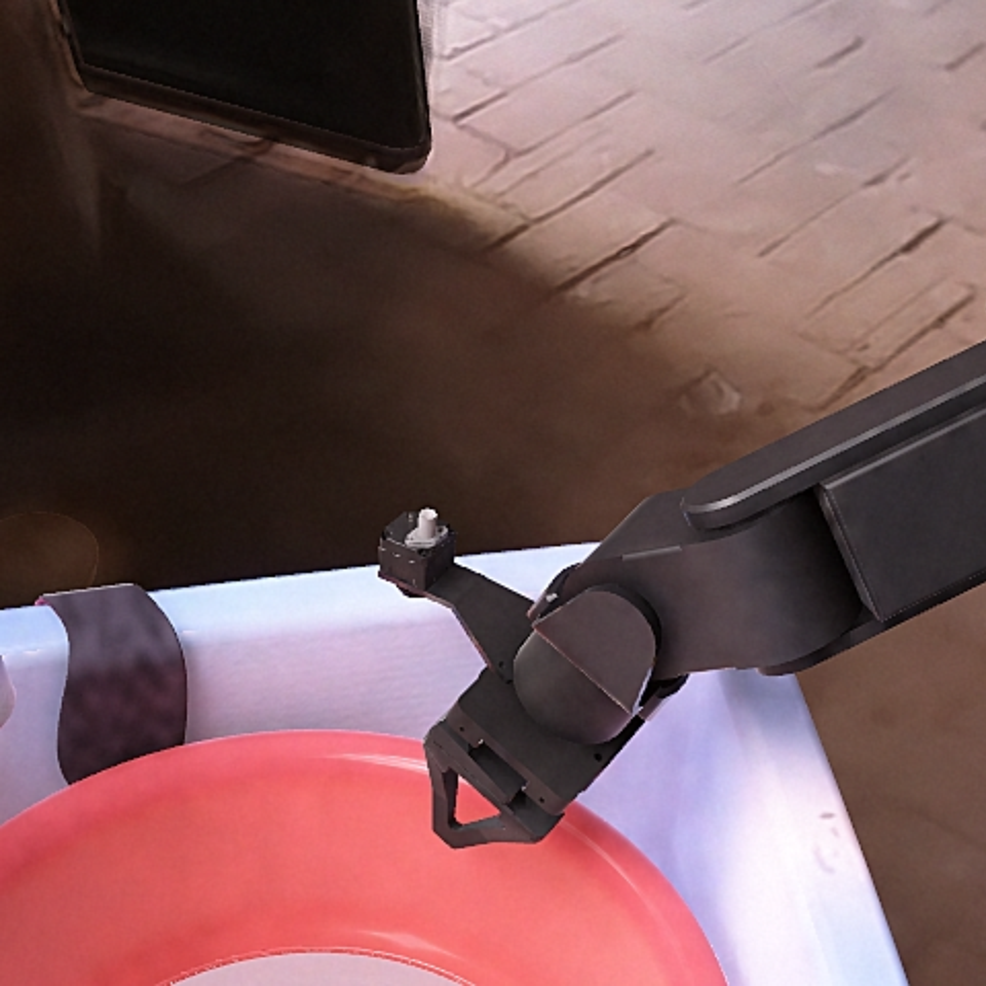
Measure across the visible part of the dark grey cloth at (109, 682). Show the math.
Real size ≈ 5.5 cm
Edge pixels: (63, 689), (186, 671)
Apparent size = √((186 - 63)² + (689 - 671)²) = 124 px
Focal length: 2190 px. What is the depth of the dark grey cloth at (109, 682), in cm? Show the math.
Depth = focal length × real size / apparent size = 2190 × 5.5 / 124 = 97.1 cm
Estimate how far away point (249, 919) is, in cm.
105.4
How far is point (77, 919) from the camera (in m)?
1.003
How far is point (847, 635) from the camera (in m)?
0.856
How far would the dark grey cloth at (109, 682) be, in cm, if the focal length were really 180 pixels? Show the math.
Depth = focal length × real size / apparent size = 180 × 5.5 / 124 = 8.0 cm
